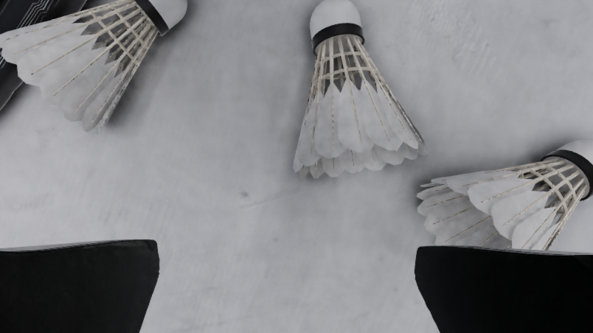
How far does the white shuttlecock seen at (327, 144) sit from the surface at (569, 231)?
A. 0.237 metres
B. 0.152 metres
C. 0.098 metres
D. 0.369 metres

B

For this image, determine the depth of the white shuttlecock seen at (327, 144).
A. 0.331 metres
B. 0.151 metres

B

Is the surface at (109, 65) further back in the scene than the surface at (195, 43)?
A. No
B. Yes

A

